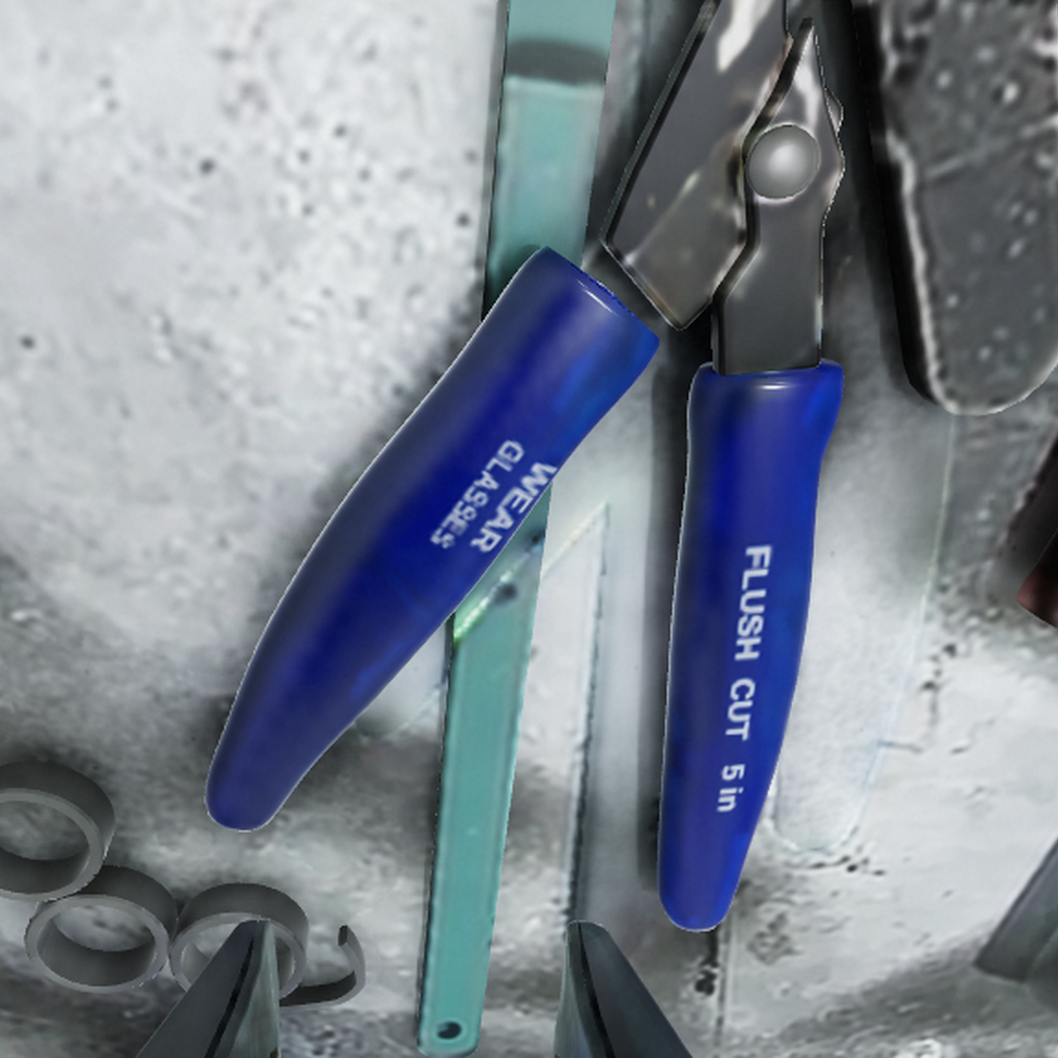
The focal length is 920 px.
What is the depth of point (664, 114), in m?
0.097
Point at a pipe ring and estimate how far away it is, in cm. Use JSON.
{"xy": [48, 878], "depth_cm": 14.2}
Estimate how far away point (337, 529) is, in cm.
11.2
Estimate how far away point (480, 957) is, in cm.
15.7
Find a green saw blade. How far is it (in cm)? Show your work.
Location: (456, 893)
Edge pixels: (441, 762), (513, 772)
Span in pixels = √((513 − 441)² + (772 − 762)²) = 73 px
True span ≈ 1.1 cm
Distance = focal length × true span / span in pixels = 920 × 1.1 / 73 = 13.9 cm
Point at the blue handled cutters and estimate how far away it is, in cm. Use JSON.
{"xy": [717, 171], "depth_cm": 10.0}
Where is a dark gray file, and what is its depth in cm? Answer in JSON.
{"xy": [996, 147], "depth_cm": 10.3}
